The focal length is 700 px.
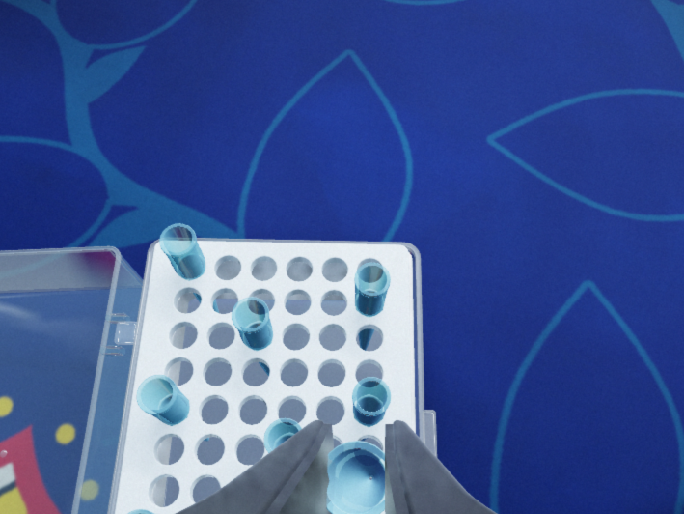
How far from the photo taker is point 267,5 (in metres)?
0.329

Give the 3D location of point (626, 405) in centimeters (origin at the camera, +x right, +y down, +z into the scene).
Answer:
(10.5, 5.5, 25.3)

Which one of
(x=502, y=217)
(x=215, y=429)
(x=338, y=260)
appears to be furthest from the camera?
(x=502, y=217)

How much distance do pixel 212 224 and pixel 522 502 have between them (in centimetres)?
15.6

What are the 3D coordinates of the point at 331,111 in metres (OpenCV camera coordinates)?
(-0.004, -0.063, 0.305)

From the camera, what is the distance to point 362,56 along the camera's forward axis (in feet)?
1.040

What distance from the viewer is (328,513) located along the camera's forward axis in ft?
0.298

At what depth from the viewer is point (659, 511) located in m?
0.239

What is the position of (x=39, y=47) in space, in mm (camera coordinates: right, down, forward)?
(-134, -93, 318)

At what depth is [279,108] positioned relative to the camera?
1.003 feet

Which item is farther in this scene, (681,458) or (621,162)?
(621,162)

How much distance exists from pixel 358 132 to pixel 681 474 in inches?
7.18

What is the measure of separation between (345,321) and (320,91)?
14.0cm

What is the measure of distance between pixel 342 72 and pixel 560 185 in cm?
10.8

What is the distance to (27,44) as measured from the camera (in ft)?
1.046

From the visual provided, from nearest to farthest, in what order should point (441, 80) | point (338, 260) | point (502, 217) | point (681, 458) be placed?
point (338, 260)
point (681, 458)
point (502, 217)
point (441, 80)

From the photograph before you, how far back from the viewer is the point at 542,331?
0.265 metres

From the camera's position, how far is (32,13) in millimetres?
326

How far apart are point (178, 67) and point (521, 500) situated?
0.228 metres

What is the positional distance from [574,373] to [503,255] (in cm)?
5.3

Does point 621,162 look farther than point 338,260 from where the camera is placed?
Yes

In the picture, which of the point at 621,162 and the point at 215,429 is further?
the point at 621,162

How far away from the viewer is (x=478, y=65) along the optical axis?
31.5cm
